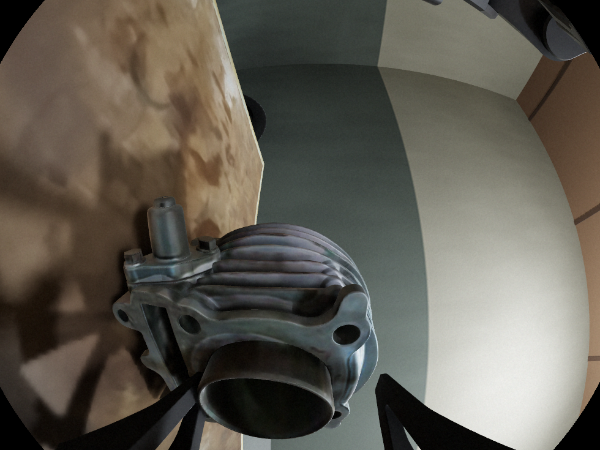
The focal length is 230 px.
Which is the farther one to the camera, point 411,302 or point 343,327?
point 411,302

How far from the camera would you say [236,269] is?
4.23 inches

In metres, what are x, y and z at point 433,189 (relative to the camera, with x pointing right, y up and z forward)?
(0.656, 0.175, 1.017)

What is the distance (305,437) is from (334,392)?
941 millimetres

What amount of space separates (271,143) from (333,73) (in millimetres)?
791

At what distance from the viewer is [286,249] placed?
114 millimetres

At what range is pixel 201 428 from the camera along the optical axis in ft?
0.23

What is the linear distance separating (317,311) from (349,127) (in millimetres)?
1272

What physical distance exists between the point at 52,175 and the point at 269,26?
176.0cm

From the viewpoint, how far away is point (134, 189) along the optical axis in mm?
108

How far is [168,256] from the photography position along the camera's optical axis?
9.1 centimetres

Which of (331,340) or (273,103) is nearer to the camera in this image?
(331,340)

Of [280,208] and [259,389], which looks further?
[280,208]

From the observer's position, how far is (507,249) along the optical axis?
864 mm

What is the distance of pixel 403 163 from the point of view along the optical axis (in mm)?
1083

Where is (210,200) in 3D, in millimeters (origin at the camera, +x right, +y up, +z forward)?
(-85, 23, 210)

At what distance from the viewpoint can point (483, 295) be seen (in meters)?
0.80

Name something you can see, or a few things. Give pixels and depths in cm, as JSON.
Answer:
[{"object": "silver cylinder block", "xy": [256, 314], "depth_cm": 8.2}]
